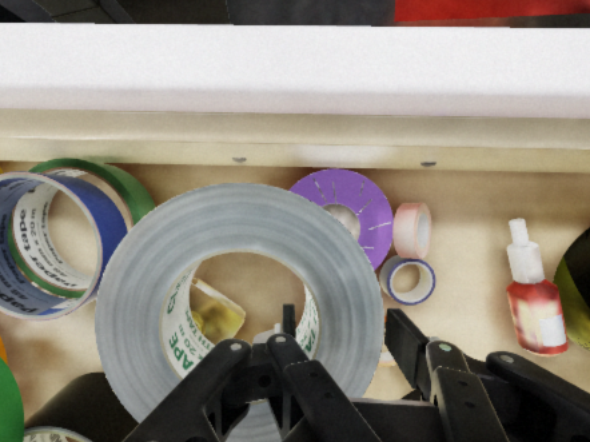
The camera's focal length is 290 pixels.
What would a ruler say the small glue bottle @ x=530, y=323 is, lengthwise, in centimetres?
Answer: 9.1
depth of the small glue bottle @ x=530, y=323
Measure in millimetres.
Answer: 187
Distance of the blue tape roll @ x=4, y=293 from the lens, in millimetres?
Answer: 169
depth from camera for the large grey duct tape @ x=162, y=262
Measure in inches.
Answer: 5.2
